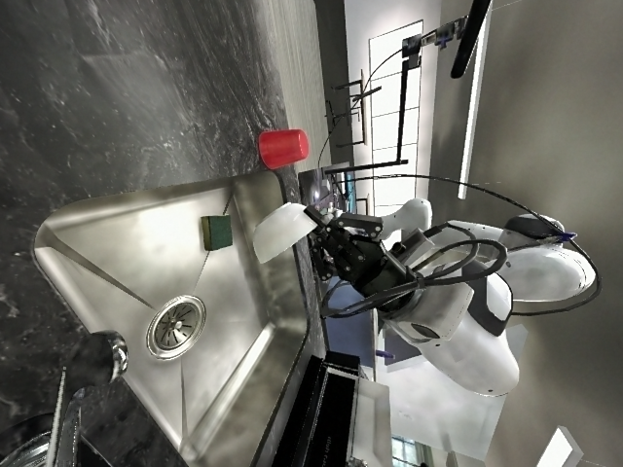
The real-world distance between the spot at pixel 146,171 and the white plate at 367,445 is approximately 68.1 centimetres.
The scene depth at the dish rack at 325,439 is 43.3 centimetres.
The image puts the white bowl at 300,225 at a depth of 25.2 centimetres.
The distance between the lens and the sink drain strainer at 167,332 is 37.6 centimetres.
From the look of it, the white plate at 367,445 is 43.6 centimetres from the camera.
